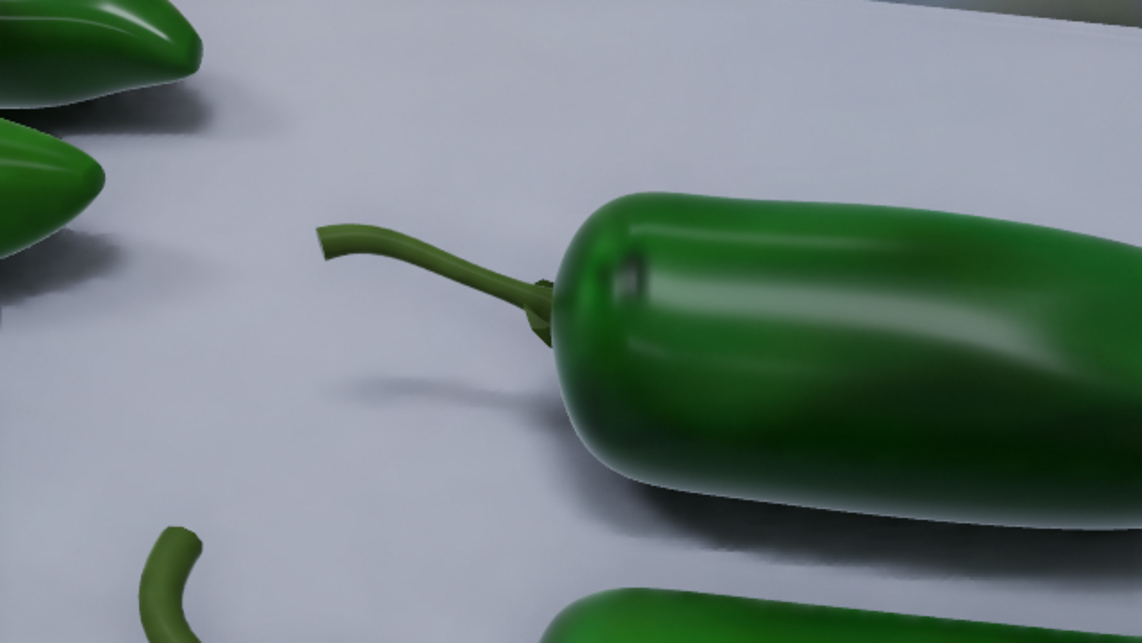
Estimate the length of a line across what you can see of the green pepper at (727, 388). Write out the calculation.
Physical size ≈ 4.1 cm
Edges: (719, 496), (743, 198)
Apparent size = sqrt((743 - 719)^2 + (496 - 198)^2) = 299 px
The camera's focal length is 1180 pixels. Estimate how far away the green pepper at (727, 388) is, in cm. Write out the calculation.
Distance = focal length * physical size / apparent size = 1180 * 4.1 / 299 = 16.2 cm
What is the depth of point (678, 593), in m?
0.128
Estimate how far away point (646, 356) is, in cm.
15.3
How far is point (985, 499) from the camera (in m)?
0.152
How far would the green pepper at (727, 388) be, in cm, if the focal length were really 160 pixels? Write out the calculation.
Distance = focal length * physical size / apparent size = 160 * 4.1 / 299 = 2.2 cm
